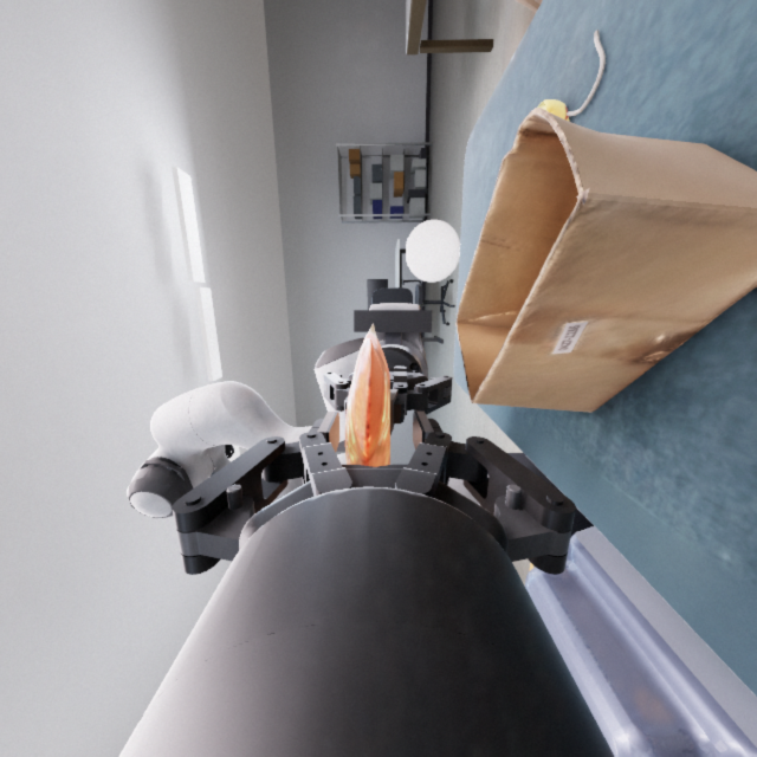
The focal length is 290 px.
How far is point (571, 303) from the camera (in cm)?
21.7
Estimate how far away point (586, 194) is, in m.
0.155
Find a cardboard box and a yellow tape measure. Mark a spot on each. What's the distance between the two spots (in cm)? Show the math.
Cardboard box: pixel (551, 261), depth ~ 19.0 cm
Yellow tape measure: pixel (548, 105), depth ~ 39.0 cm
Difference in the image plane ~ 30.8 cm
Depth difference = 39.0 - 19.0 = 20.0 cm
Straight-line distance = sqrt(difference in the image plane**2 + depth difference**2) = sqrt(30.8**2 + 20.0**2) = 36.7 cm
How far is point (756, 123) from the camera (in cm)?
19.7
